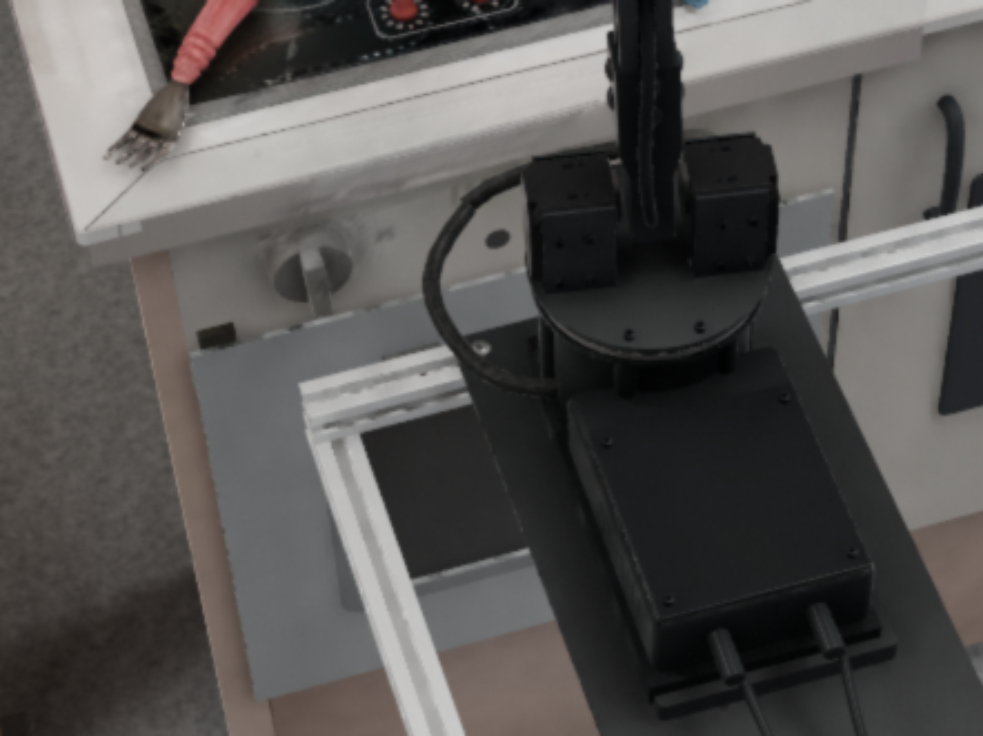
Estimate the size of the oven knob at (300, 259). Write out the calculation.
Actual span ≈ 4.0 cm
Opposite edges: (271, 245), (344, 282)
Span in the image = √((344 − 271)² + (282 − 245)²) = 82 px
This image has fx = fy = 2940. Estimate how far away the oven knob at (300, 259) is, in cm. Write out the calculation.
Depth = focal length × actual span ÷ span in the image = 2940 × 4.0 ÷ 82 = 143.4 cm
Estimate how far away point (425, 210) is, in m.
1.376
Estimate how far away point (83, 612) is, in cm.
200.4
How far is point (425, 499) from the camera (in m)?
1.558
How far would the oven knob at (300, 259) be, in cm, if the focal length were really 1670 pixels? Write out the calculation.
Depth = focal length × actual span ÷ span in the image = 1670 × 4.0 ÷ 82 = 81.5 cm
